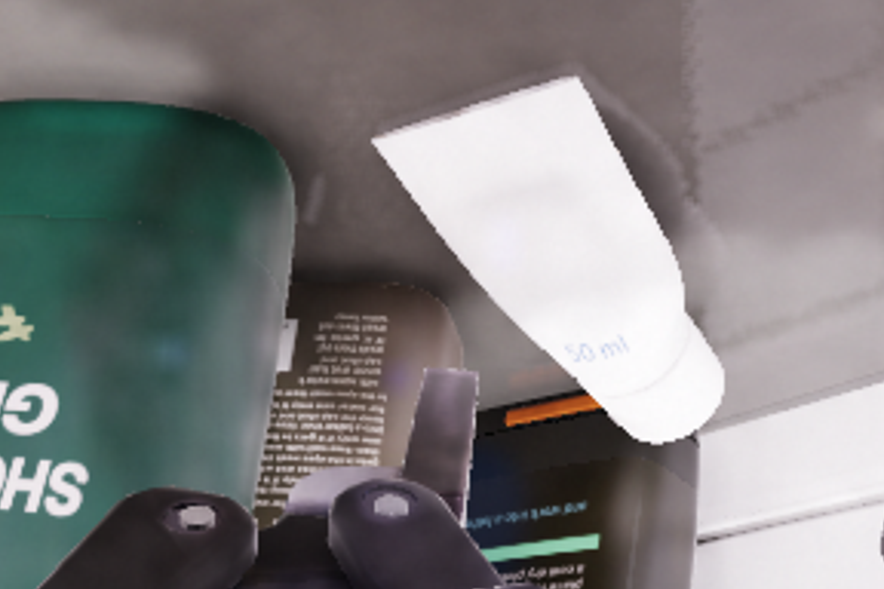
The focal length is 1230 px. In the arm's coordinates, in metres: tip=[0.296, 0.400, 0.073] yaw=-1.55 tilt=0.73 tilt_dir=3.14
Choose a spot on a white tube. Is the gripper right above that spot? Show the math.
White tube: at (612, 283)
Where the gripper would land: (692, 41)
Error right in the image ~ -0.005 m
Error up in the image ~ -0.054 m
Image right, in the arm's axes = (cos(yaw), sin(yaw)) = (cos(-1.55), sin(-1.55)) = (0.021, -1.000)
Image up, in the arm's axes = (-sin(yaw), cos(yaw)) = (1.000, 0.021)
Move = error right * image right + error up * image up = -0.005 * (0.021, -1.000) + (-0.054) * (1.000, 0.021) = (-0.054, 0.004) m
Target = tip + move = (0.296, 0.400) + (-0.054, 0.004) = (0.242, 0.404) m
Distance to move = sqrt((-0.054)**2 + 0.004**2) = 0.054 m
Lined up (within 0.02 m)? 0.054 >= 0.02, so no
